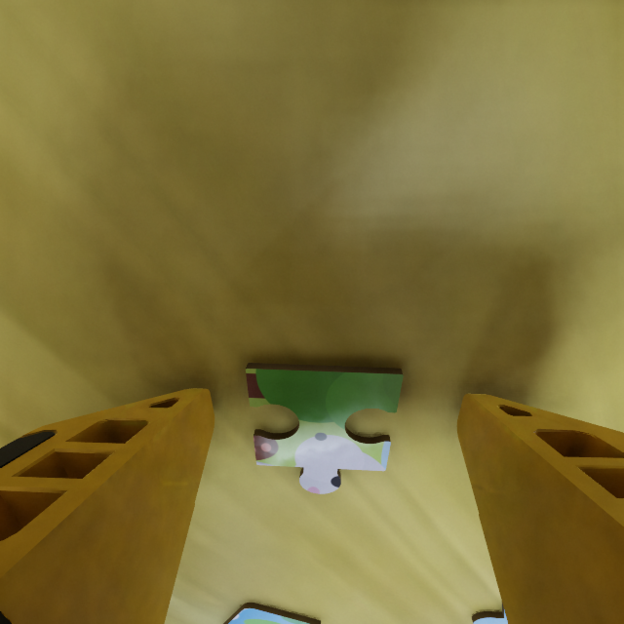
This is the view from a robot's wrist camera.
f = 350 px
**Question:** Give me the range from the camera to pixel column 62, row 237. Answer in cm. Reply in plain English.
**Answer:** Pixel column 62, row 237 sits 8.1cm from the camera.

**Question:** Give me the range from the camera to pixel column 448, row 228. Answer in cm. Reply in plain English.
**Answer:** Pixel column 448, row 228 sits 7.6cm from the camera.

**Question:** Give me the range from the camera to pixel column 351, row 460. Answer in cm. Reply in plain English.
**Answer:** Pixel column 351, row 460 sits 11.2cm from the camera.

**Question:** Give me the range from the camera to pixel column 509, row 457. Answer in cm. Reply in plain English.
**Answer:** Pixel column 509, row 457 sits 7.2cm from the camera.

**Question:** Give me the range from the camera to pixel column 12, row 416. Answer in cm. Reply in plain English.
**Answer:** Pixel column 12, row 416 sits 11.4cm from the camera.

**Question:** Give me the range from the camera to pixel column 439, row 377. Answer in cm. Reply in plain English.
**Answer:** Pixel column 439, row 377 sits 9.7cm from the camera.

